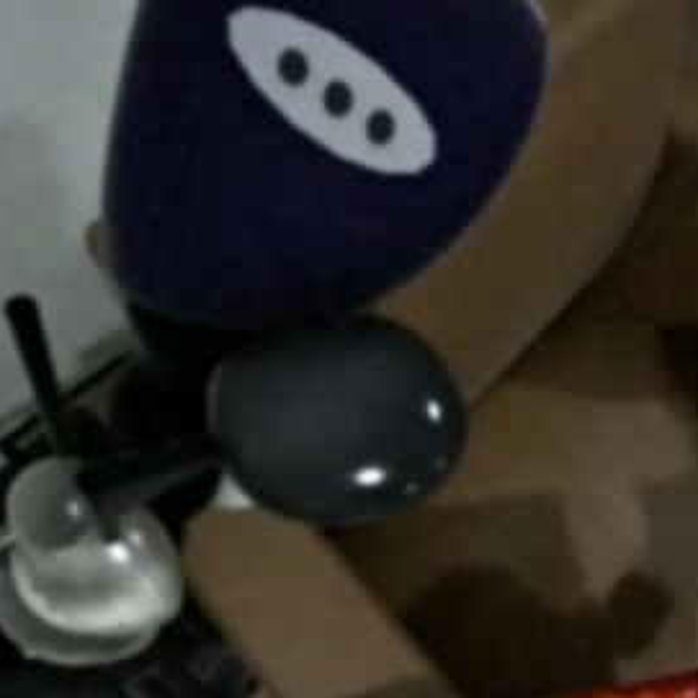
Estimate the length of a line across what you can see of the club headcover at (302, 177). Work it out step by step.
True size ≈ 12.6 cm
Endpoints: (111, 123), (473, 226)
Size in pixels = √((473 - 111)² + (226 - 123)²) = 376 px
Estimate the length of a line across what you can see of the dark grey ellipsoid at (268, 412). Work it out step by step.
True size ≈ 6.2 cm
Endpoints: (262, 332), (278, 517)
Size in pixels = √((278 - 262)² + (517 - 332)²) = 186 px
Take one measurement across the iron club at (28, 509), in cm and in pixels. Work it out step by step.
True size ≈ 3.9 cm
Endpoints: (20, 474), (41, 558)
Size in pixels = √((41 - 20)² + (558 - 474)²) = 87 px
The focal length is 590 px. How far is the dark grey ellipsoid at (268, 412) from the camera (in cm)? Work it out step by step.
Distance = focal length × true size / size in pixels = 590 × 6.2 / 186 = 19.7 cm
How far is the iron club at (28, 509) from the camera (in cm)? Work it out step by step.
Distance = focal length × true size / size in pixels = 590 × 3.9 / 87 = 26.4 cm
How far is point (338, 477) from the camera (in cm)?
17.9
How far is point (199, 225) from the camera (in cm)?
18.4
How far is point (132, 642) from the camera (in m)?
0.293
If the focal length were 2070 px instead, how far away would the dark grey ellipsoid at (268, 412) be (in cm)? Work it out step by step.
Distance = focal length × true size / size in pixels = 2070 × 6.2 / 186 = 69.0 cm
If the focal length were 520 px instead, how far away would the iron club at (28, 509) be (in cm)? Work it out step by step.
Distance = focal length × true size / size in pixels = 520 × 3.9 / 87 = 23.3 cm
